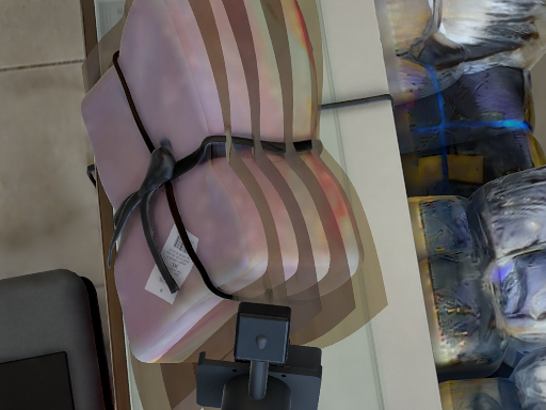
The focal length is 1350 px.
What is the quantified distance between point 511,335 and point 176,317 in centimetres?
55.7

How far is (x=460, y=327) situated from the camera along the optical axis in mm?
1624

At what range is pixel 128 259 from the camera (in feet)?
4.26

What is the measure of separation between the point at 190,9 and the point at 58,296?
33.97 inches

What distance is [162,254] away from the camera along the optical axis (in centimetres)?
126.3

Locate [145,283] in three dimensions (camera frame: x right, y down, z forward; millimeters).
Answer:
(-121, 74, 1274)

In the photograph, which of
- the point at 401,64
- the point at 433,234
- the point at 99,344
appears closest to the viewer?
the point at 433,234

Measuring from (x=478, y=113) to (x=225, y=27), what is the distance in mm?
744

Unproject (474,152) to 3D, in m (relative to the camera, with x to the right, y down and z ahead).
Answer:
(0.279, -0.073, 1.865)

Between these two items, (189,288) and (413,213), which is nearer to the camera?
(189,288)

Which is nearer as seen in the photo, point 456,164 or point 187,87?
point 187,87

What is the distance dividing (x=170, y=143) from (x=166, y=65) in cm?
7.5

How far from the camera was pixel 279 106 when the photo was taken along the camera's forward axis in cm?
121.6

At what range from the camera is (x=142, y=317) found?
127.3cm

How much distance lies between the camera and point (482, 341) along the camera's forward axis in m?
1.63

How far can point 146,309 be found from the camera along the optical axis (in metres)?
1.27

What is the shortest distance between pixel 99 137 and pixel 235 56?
223mm

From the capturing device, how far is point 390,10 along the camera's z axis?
6.087ft

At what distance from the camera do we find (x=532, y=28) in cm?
185.5

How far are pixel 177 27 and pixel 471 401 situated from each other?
24.97 inches

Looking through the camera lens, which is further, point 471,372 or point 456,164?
point 456,164

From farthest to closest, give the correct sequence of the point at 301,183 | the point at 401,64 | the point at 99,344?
the point at 99,344, the point at 401,64, the point at 301,183

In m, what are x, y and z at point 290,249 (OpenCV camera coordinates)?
(0.015, 0.037, 1.136)
